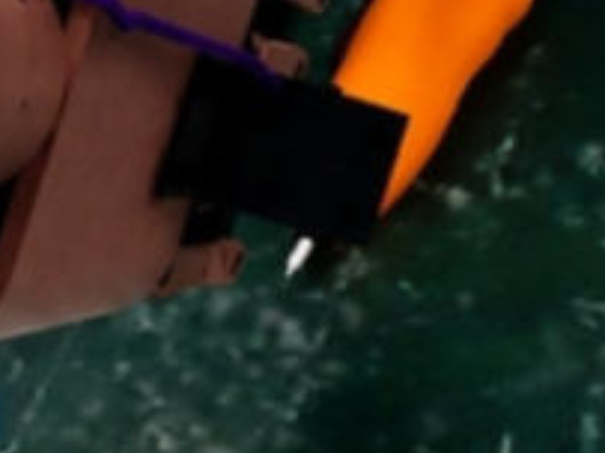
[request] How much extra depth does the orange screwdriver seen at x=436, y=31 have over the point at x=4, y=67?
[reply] 376 mm
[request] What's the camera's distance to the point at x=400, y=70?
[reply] 616 mm
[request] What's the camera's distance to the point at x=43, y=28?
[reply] 277 mm
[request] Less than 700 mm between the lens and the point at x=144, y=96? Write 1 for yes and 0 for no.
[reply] 1
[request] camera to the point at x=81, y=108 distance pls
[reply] 291 mm
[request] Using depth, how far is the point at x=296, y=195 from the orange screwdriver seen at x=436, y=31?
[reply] 290 mm
